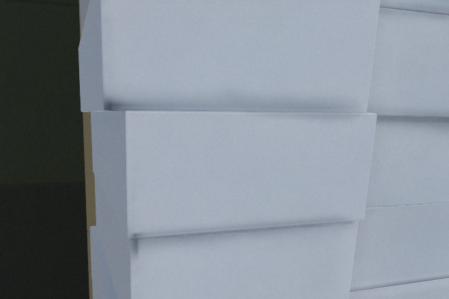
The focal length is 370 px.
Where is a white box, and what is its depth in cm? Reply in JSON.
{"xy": [180, 177], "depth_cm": 12.2}
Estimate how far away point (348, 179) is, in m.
0.14
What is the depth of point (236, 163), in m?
0.13
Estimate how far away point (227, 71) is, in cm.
12.0
